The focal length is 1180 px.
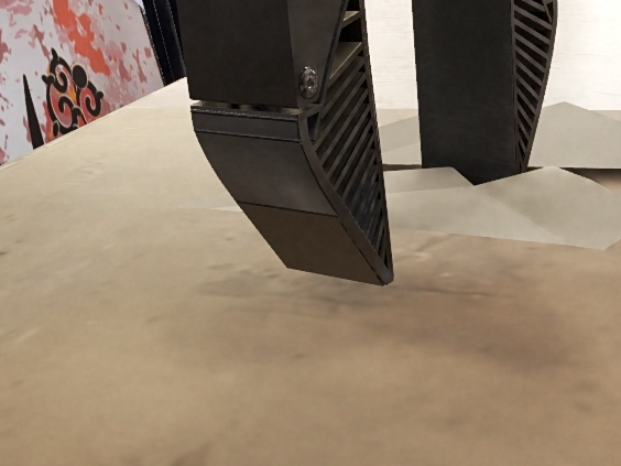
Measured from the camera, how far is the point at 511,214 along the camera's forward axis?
24.7 centimetres

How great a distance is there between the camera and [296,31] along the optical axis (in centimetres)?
20.8

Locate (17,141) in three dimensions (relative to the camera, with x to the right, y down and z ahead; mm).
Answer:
(-294, -92, 1170)

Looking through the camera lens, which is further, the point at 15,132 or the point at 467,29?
the point at 15,132

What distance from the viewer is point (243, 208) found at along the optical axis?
241 mm

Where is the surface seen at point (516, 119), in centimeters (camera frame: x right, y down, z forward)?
(4.9, -2.7, 28.3)

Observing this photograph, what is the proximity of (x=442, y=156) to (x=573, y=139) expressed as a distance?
0.087m

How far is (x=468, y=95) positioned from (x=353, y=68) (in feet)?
0.226

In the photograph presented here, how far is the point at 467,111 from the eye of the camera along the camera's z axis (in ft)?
0.946

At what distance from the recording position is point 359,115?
22.9 centimetres

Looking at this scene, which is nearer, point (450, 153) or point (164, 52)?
point (450, 153)

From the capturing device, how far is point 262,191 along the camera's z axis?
232 mm

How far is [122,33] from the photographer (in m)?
1.366

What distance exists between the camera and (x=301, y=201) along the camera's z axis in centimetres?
22.8

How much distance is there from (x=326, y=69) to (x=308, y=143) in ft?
0.047

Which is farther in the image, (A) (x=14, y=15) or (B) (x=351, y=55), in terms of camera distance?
(A) (x=14, y=15)

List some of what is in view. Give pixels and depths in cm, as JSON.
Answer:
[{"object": "pale grey card", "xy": [486, 210], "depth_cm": 25.1}]

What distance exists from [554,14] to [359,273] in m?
0.093
